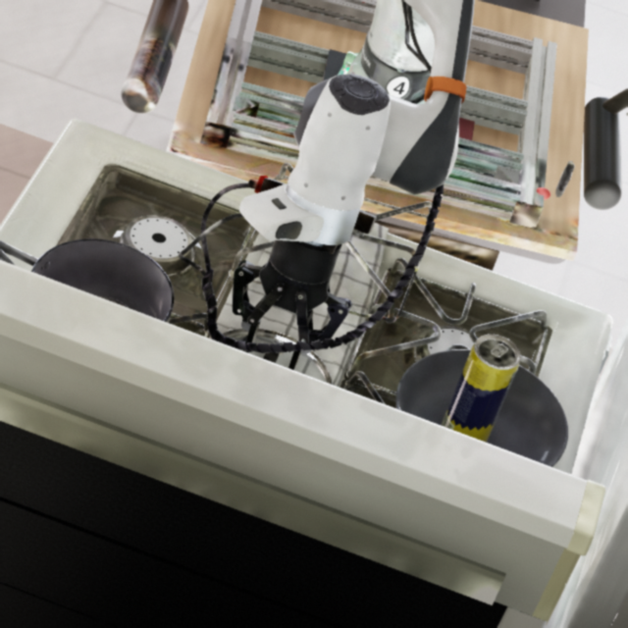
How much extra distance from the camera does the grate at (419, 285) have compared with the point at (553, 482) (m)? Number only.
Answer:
0.53
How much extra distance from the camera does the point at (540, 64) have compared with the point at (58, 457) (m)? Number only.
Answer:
1.07
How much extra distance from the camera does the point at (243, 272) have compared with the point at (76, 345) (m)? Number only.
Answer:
0.32
